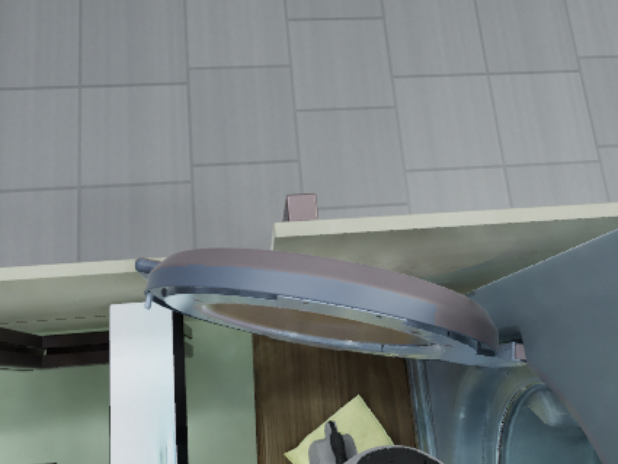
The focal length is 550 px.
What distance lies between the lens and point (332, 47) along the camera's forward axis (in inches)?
67.15

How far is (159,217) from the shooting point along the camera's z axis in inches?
59.74

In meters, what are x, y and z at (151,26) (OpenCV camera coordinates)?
(-0.468, -0.610, 1.669)

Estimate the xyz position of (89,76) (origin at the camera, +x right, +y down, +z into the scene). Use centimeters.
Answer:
(-63.2, -44.7, 160.9)

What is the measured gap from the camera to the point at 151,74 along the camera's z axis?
1628 mm

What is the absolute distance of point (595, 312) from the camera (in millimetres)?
284

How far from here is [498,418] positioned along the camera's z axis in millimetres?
476

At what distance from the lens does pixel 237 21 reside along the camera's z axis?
1.700 m

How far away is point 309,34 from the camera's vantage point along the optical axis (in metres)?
1.710

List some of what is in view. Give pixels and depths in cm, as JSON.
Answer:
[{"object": "washing machine door", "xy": [381, 314], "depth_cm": 28.3}]

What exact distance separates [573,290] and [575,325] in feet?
0.063

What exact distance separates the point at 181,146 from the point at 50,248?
1.463 ft

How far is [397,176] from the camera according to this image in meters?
1.612

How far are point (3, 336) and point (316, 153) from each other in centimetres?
114.5

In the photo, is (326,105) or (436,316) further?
(326,105)

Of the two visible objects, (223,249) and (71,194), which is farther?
(71,194)

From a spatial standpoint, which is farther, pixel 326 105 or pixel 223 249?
pixel 326 105

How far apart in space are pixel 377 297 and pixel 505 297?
144 mm
